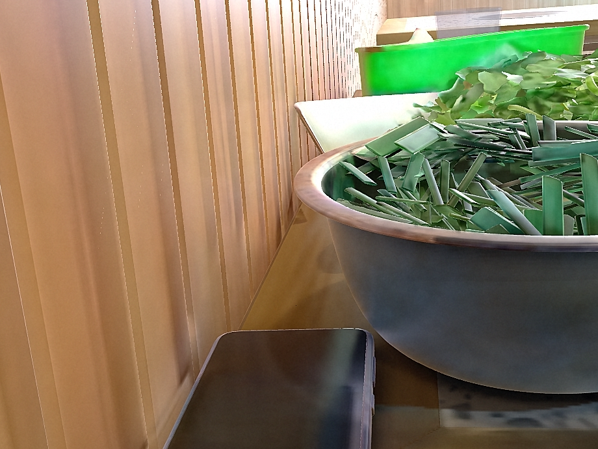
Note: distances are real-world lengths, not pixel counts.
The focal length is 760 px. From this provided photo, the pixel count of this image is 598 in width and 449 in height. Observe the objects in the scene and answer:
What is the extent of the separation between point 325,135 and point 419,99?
0.293 ft

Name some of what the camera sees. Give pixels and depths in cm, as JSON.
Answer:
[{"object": "leek strip", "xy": [413, 139], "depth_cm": 37.6}]

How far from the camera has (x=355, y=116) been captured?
0.662 meters

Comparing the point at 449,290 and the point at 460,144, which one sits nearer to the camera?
the point at 449,290

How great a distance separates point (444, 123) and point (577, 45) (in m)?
0.178

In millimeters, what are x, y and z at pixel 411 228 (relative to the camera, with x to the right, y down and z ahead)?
(39, 1, 263)

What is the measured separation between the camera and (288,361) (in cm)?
32.5

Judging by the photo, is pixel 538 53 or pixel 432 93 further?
pixel 432 93

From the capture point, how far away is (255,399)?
0.296m

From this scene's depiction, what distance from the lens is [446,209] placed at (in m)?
0.325

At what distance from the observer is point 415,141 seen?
0.375 m

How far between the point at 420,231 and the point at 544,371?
0.073 m

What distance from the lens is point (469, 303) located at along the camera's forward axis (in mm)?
271

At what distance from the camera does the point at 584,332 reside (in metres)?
0.264

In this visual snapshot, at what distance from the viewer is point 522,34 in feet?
2.163

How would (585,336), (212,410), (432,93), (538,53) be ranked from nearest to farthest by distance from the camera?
(585,336) < (212,410) < (538,53) < (432,93)

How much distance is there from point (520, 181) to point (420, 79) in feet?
1.076

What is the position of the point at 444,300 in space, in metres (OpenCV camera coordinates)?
(0.053, 0.027, 0.277)
